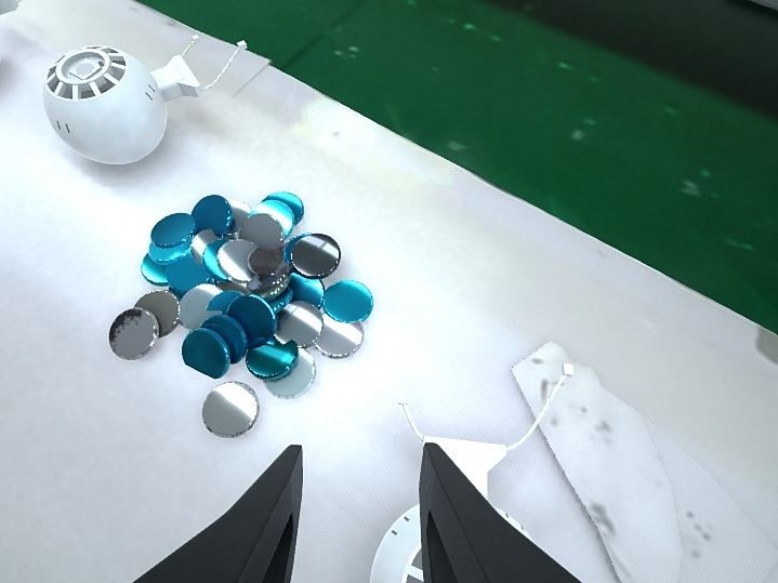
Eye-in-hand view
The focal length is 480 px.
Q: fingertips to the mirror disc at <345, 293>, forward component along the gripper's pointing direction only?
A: 0.149 m
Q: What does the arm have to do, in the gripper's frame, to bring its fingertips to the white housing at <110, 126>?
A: Left: 0.143 m, then up: 0.059 m, then forward: 0.192 m
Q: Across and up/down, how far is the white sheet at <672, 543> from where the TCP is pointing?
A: Right: 0.130 m, then down: 0.095 m
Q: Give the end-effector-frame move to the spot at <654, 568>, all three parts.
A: Right: 0.120 m, then down: 0.101 m, then forward: 0.050 m
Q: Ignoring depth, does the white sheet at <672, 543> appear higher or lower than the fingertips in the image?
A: Lower
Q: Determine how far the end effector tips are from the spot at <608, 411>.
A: 0.165 m
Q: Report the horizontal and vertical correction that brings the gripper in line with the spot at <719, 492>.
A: Right: 0.157 m, then down: 0.083 m
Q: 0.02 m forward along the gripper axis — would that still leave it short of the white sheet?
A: Yes
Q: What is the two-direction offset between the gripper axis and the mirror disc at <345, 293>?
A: Left: 0.012 m, then down: 0.021 m
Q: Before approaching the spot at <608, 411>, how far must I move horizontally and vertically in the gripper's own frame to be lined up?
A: Right: 0.115 m, then down: 0.060 m
